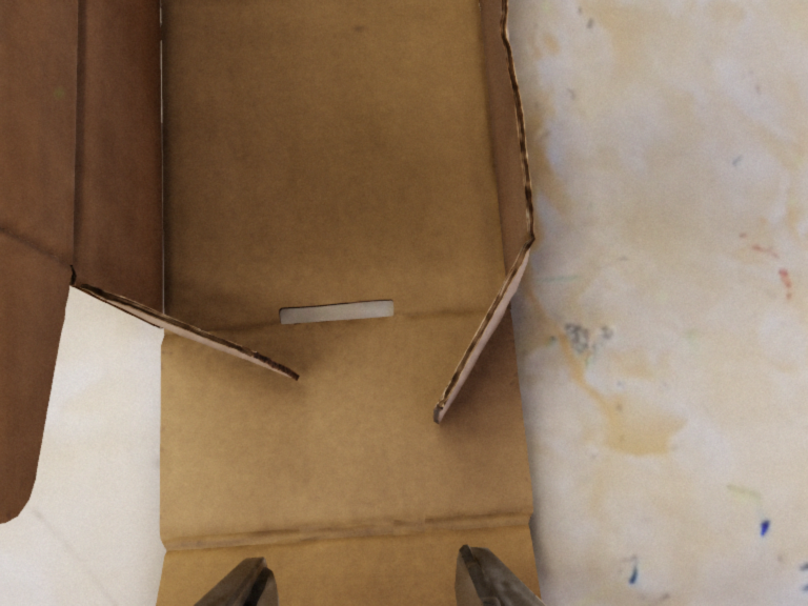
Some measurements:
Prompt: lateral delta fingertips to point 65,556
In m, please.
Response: That's 0.075 m left.

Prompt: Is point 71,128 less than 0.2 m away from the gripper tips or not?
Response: Yes.

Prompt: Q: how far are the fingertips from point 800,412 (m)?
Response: Something like 0.126 m.

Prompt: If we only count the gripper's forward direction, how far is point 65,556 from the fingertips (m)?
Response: Approx. 0.039 m.

